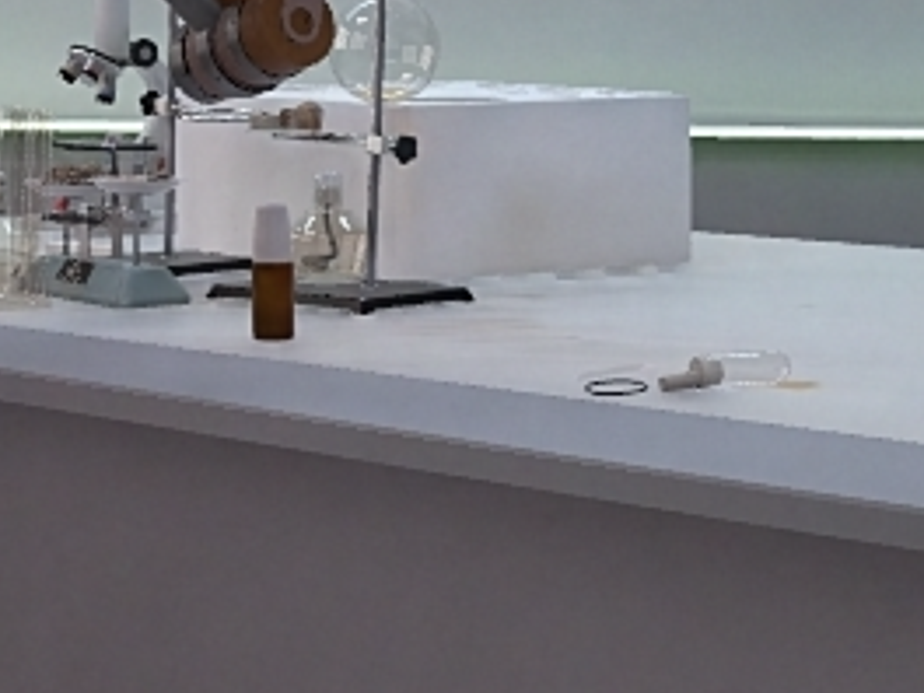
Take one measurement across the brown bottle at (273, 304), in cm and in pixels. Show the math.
Real span ≈ 6.1 cm
Edges: (273, 262), (273, 343)
Apparent span = 343 - 262 = 81 px
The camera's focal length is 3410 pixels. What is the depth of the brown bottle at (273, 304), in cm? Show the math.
Distance = focal length * real span / apparent span = 3410 * 6.1 / 81 = 256.8 cm
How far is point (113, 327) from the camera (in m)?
2.677
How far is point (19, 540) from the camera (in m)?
2.660
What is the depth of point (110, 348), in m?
2.562
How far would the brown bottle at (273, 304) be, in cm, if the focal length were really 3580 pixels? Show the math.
Distance = focal length * real span / apparent span = 3580 * 6.1 / 81 = 269.6 cm
